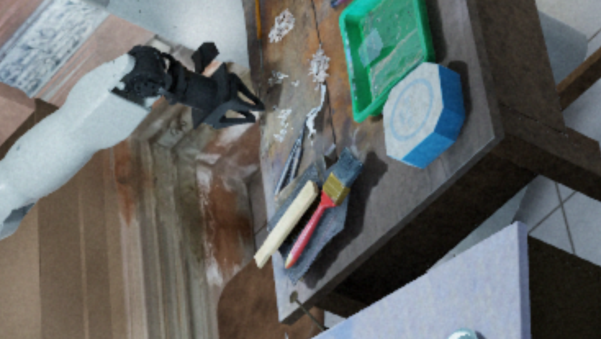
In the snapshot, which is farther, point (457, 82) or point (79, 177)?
point (79, 177)

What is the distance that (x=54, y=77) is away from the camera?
5230mm

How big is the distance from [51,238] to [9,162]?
126.3 cm

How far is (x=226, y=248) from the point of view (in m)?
5.215

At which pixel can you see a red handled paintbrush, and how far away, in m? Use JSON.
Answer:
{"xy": [331, 190], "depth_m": 3.466}

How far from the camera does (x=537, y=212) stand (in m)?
4.454

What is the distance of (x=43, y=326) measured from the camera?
4.861 m

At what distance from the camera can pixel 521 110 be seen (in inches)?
133.75

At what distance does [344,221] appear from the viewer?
3.440m

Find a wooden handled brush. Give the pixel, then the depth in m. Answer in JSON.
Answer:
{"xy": [284, 233], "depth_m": 3.517}

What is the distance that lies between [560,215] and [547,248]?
1.243 m

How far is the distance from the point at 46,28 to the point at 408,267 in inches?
68.45

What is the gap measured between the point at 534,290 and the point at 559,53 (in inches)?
52.47

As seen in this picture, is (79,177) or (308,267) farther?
(79,177)

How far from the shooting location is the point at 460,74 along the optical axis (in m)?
3.382

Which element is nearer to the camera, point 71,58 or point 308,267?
point 308,267

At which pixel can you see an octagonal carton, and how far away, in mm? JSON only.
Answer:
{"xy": [431, 118], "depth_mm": 3325}

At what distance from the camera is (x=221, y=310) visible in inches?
174.74

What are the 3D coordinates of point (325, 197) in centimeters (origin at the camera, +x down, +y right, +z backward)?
(4.2, 3.8, -347.6)

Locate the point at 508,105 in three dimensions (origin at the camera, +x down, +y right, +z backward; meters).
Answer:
(-0.095, 0.310, -3.382)
